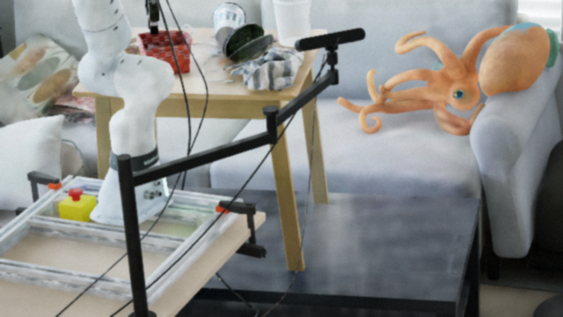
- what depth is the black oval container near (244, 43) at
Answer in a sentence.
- I'd estimate 4.29 m.
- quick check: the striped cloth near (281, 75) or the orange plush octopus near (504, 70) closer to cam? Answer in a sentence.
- The striped cloth is closest.
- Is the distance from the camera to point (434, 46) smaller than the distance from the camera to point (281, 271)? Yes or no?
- No
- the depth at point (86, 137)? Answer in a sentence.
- Its depth is about 5.09 m.
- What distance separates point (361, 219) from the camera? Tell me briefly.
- About 4.48 m from the camera.
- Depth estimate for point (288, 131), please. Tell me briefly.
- 5.07 m, roughly.
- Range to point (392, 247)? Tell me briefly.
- Roughly 4.31 m.
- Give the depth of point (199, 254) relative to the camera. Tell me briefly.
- Maybe 3.68 m.
